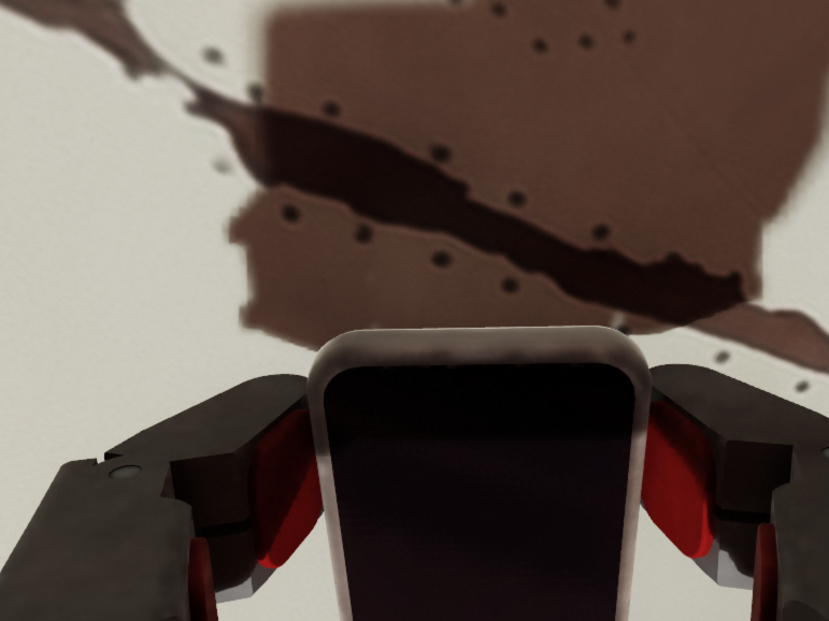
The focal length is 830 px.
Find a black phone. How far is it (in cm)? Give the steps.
Position in the image: (434, 546)
Endpoints: (320, 489), (641, 489)
Size in the image = 641 − 320 = 321 px
Actual size ≈ 7.6 cm
Depth = focal length × actual size / size in the image = 830 × 7.6 / 321 = 19.7 cm
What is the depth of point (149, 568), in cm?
12.6
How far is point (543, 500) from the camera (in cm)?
19.8
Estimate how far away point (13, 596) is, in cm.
12.0
